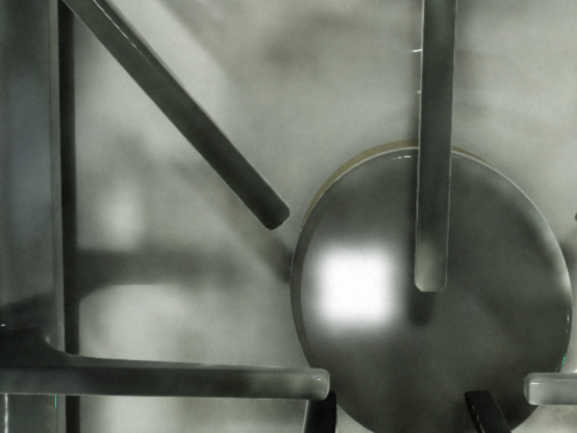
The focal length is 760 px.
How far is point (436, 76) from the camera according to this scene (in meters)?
0.152

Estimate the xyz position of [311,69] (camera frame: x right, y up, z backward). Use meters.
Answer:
(0.006, 0.039, -0.199)

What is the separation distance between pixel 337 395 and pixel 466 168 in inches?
2.66

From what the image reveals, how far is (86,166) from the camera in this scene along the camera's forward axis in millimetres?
212

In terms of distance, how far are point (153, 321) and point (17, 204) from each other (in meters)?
0.050

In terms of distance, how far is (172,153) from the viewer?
208 mm

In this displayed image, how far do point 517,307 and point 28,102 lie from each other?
0.132 meters

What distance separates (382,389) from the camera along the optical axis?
197mm

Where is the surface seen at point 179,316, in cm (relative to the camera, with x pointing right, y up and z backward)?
(-3.0, -2.8, -21.5)

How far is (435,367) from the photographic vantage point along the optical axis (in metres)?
0.195

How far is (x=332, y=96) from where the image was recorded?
0.198m

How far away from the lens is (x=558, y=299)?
7.41 inches

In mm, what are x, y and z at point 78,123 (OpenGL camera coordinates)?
(-57, 26, -210)

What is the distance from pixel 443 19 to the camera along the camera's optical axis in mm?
150

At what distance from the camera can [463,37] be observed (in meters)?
0.193
